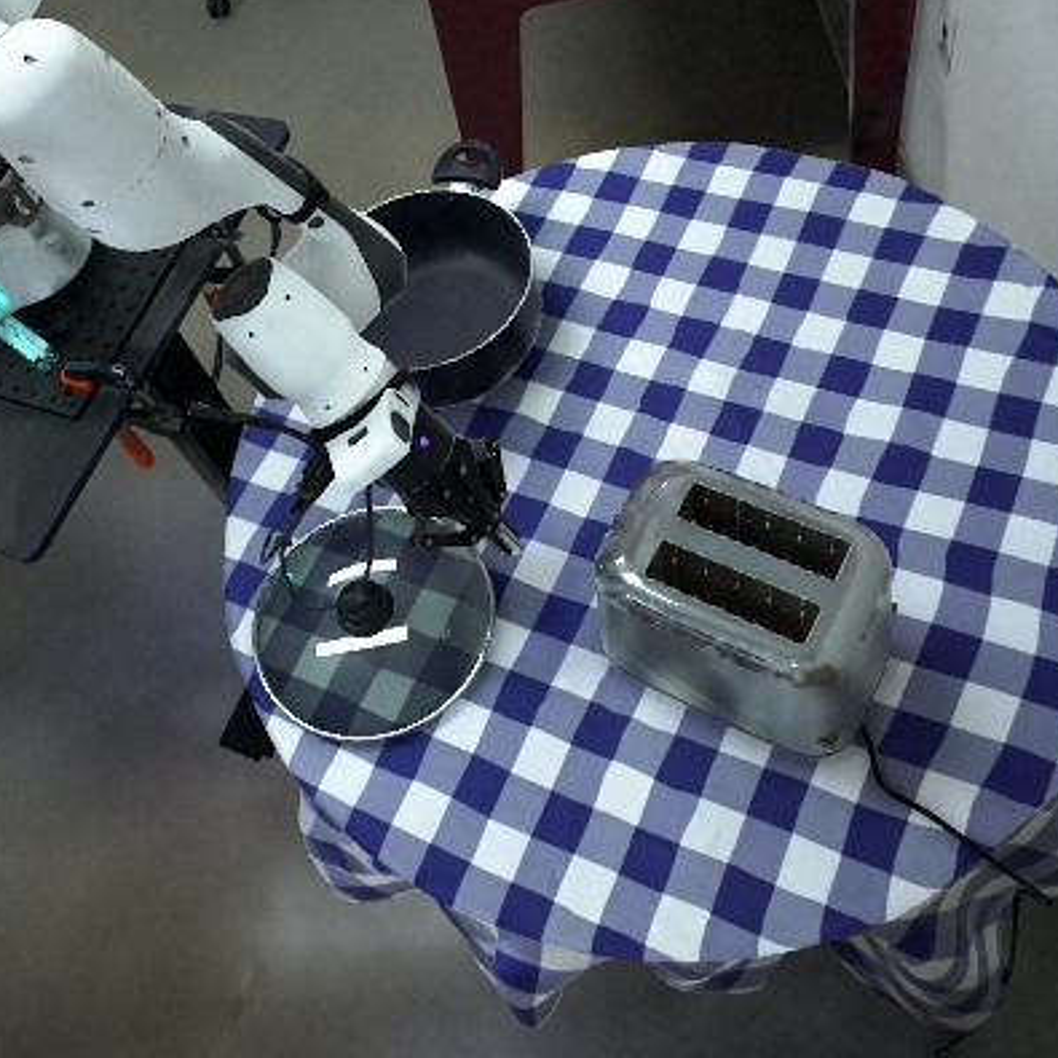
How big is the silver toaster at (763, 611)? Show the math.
Actual size ≈ 25.8 cm
Endpoints: (603, 538), (886, 667)
Size in pixels = √((886 − 603)² + (667 − 538)²) = 311 px
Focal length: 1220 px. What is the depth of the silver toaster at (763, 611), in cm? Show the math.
Depth = focal length × actual size ÷ size in pixels = 1220 × 25.8 ÷ 311 = 101.2 cm
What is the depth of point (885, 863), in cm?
98.6
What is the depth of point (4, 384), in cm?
132.9
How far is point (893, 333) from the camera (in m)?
1.243
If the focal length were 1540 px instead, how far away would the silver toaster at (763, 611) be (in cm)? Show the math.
Depth = focal length × actual size ÷ size in pixels = 1540 × 25.8 ÷ 311 = 127.8 cm
